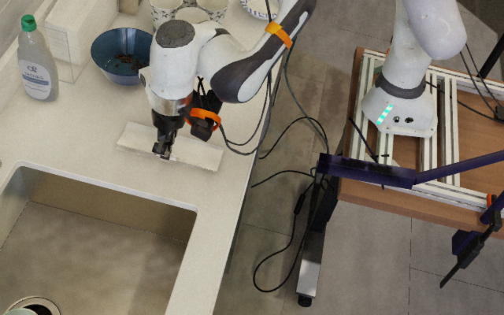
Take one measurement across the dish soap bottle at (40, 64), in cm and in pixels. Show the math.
Actual size ~ 8.7 cm
Endpoints: (19, 69), (55, 62)
Size in pixels = sqrt((55 - 19)**2 + (69 - 62)**2) = 37 px
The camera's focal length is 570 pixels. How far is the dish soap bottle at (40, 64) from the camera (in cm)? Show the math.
Depth = focal length * actual size / size in pixels = 570 * 8.7 / 37 = 134.0 cm
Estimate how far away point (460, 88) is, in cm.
180.3
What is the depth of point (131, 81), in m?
1.39
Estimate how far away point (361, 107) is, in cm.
163.8
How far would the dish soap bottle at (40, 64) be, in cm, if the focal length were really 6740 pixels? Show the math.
Depth = focal length * actual size / size in pixels = 6740 * 8.7 / 37 = 1584.8 cm
